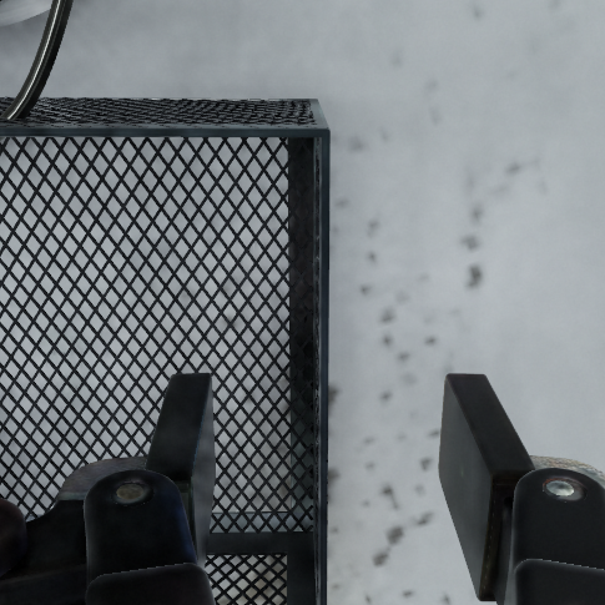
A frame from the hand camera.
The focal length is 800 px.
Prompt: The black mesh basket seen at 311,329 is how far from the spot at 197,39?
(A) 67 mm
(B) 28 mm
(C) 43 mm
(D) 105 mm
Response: A

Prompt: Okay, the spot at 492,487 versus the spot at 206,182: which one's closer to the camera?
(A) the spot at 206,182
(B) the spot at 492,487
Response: B

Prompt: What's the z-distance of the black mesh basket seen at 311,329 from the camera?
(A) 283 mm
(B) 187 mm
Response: B

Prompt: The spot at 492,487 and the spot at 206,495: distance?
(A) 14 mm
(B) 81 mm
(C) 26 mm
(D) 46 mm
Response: D

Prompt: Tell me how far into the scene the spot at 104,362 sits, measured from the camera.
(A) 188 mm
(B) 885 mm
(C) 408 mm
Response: A

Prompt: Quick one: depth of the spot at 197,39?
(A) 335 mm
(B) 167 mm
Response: B

